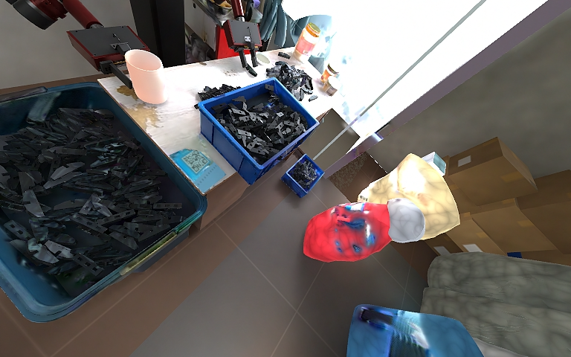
deeper of point <149, 172> and the jar near <308, 42> ... jar near <308, 42>
point <368, 242> behind point <40, 131> (depth) (centimetres) ... 47.7
distance from camera to point <271, 86> (centimetres) ... 65.9
